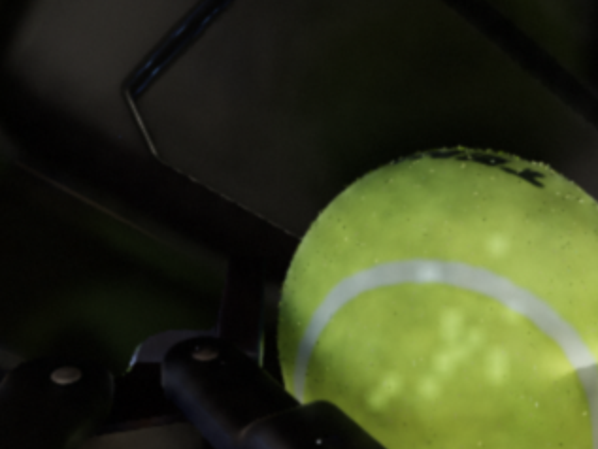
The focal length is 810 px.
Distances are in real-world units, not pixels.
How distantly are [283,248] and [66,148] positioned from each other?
0.054 m

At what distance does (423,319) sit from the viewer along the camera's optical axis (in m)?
0.119

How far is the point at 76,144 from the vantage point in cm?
16.5

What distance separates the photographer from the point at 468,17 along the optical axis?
134 millimetres

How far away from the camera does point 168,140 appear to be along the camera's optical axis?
15.9 cm

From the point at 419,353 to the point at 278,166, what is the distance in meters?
0.058

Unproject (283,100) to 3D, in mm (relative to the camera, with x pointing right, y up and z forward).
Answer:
(-3, 23, 149)

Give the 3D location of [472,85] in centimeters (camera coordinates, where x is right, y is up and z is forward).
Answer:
(3.2, 2.5, 14.5)

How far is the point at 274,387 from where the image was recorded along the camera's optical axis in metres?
0.107

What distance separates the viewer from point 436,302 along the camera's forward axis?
0.119 meters

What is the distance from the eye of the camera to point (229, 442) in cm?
9.9

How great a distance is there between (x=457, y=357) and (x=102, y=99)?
84mm

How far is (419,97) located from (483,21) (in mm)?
19

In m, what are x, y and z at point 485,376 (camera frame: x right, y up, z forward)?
(0.027, -0.021, 0.116)

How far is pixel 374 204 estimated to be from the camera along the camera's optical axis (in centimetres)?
13.3

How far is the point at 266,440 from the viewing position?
0.091 m
